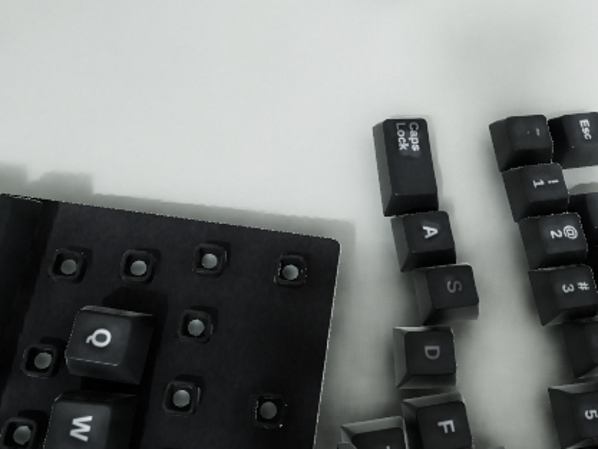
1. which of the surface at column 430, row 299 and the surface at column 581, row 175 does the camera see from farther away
surface at column 581, row 175
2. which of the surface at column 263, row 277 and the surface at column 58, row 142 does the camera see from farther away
surface at column 58, row 142
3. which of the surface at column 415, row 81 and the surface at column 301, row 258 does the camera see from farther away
surface at column 415, row 81
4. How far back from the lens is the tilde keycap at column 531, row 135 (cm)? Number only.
17.6
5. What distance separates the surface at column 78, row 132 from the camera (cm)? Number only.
18.3
